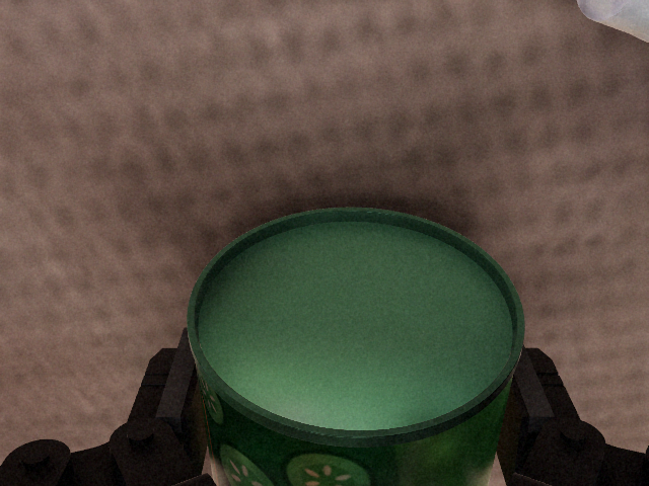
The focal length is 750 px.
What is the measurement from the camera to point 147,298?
212mm

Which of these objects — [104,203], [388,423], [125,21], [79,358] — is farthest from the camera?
[79,358]

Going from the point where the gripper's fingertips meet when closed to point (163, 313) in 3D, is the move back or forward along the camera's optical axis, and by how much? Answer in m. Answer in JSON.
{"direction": "forward", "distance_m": 0.026}

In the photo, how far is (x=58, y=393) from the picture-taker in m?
0.24

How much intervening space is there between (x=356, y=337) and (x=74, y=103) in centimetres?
8.4

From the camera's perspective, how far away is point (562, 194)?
0.617ft

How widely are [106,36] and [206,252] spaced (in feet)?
0.21

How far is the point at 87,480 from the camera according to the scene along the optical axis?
0.14 metres

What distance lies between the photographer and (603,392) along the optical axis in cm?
23.9

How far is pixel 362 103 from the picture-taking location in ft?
0.56

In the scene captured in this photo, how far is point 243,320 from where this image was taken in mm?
154

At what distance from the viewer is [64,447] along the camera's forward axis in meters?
0.14

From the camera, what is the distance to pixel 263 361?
0.476 ft

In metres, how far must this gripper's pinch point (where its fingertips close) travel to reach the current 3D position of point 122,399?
0.09

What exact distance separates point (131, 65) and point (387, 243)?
0.07 m

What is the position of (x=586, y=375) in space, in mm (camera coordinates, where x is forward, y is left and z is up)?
(233, -81, -41)

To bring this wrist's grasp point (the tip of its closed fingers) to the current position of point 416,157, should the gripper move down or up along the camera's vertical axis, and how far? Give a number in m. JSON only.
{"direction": "up", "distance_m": 0.050}

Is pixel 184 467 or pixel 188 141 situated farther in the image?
pixel 188 141

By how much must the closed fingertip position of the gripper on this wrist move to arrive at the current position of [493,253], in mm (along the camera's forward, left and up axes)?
(11, -39, 26)

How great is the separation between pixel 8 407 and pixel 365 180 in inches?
5.69

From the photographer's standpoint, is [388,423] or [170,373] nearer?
[388,423]

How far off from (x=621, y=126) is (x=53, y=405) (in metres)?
0.19

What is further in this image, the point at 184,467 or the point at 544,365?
the point at 544,365

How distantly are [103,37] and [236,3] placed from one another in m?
0.03

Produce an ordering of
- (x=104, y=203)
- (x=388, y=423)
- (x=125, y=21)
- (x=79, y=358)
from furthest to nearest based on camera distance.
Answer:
(x=79, y=358)
(x=104, y=203)
(x=125, y=21)
(x=388, y=423)

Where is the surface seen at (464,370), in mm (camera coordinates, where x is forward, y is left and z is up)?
(143, -27, -24)

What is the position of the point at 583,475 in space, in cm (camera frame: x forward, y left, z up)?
(13.5, -4.6, -4.2)
